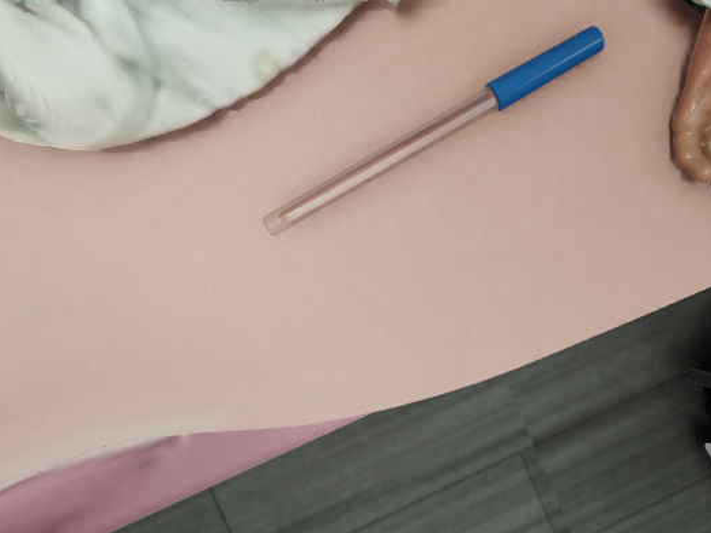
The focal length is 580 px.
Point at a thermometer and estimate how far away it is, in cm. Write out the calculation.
Location: (504, 92)
Edges: (264, 224), (603, 36)
Span in pixels = sqrt((603 - 264)^2 + (224 - 36)^2) = 388 px
Real span ≈ 12.4 cm
Depth = focal length * real span / span in pixels = 580 * 12.4 / 388 = 18.5 cm
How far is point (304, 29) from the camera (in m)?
0.175
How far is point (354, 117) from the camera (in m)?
0.190
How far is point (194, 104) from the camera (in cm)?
16.9
